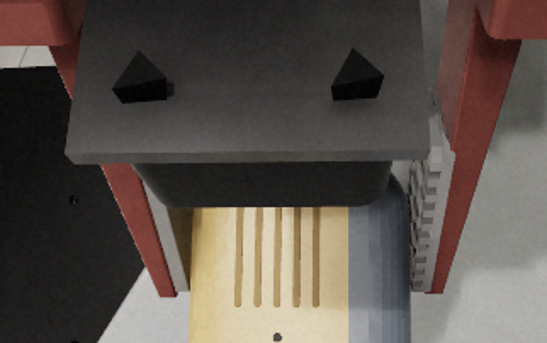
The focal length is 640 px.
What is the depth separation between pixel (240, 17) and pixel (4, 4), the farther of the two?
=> ~0.030 metres.
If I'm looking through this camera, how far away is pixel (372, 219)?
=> ~0.132 metres.
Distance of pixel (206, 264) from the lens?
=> ~0.134 metres.
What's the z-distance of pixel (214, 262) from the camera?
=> ~0.134 metres.
